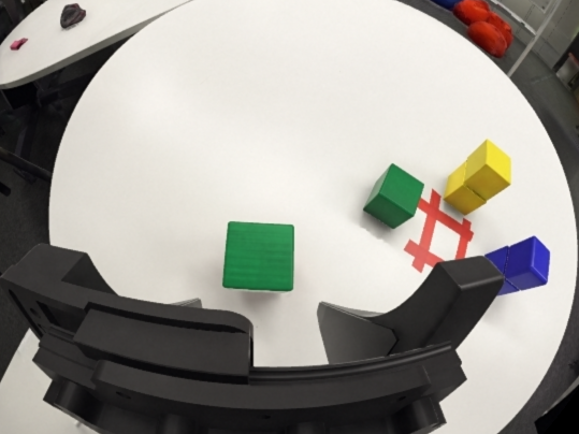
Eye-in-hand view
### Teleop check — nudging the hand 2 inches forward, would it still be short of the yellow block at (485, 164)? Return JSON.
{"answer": true}

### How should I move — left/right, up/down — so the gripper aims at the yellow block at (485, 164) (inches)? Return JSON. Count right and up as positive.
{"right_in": 10.4, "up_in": 2.4}

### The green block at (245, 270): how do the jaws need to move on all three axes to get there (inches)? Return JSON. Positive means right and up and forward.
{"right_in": -0.4, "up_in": 0.3, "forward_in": 1.1}

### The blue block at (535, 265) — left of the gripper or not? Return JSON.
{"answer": false}

